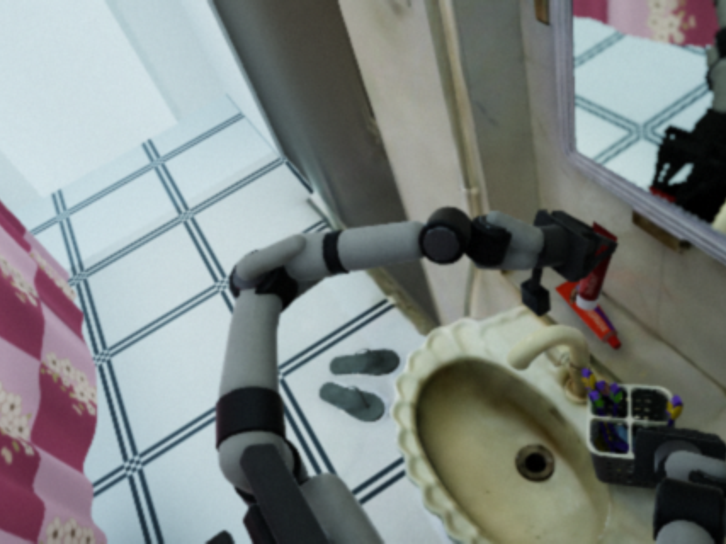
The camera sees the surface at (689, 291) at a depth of 0.934 m.
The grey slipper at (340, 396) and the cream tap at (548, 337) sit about 1.380 m from each other.
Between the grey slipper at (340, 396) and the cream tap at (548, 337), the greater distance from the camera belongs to the grey slipper.
